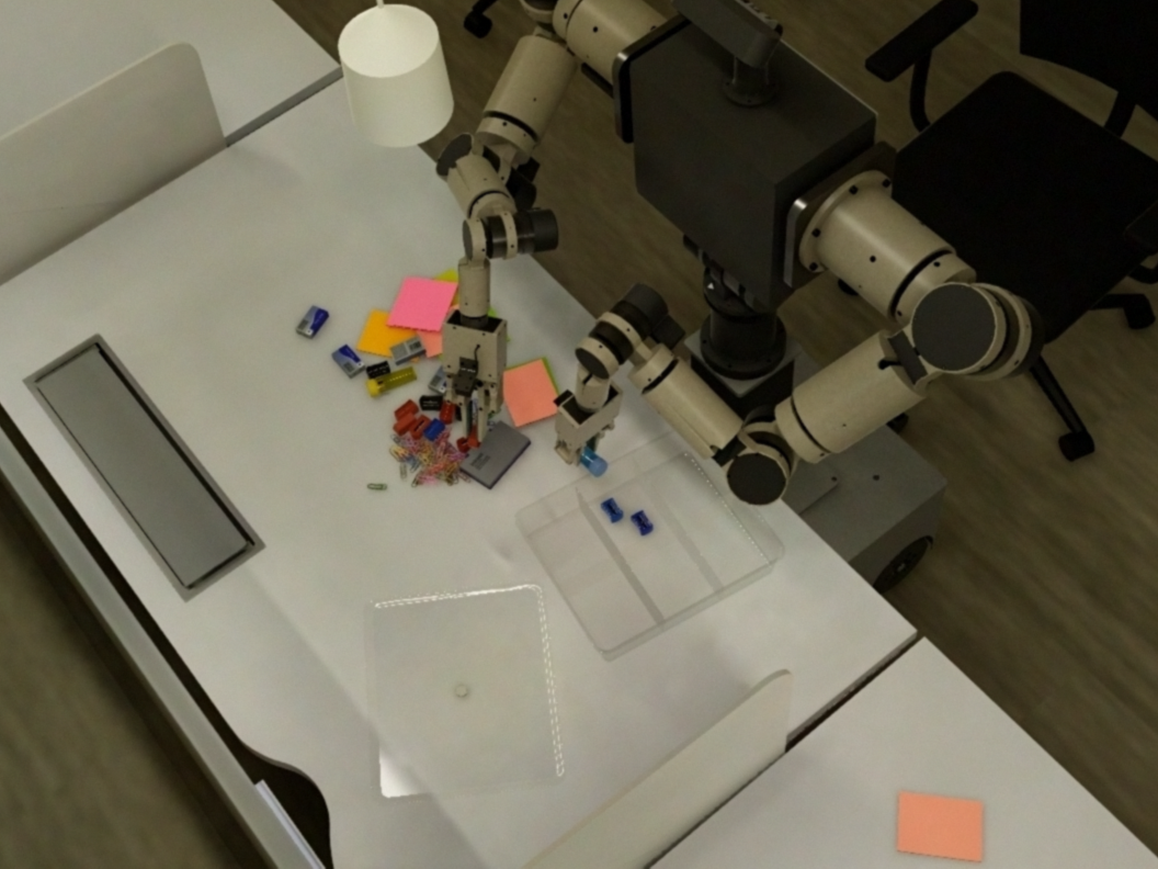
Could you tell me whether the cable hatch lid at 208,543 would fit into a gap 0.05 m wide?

no

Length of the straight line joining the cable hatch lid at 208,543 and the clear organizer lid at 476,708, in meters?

0.5

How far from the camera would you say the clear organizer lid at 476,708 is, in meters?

2.3

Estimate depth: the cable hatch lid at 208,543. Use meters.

2.5

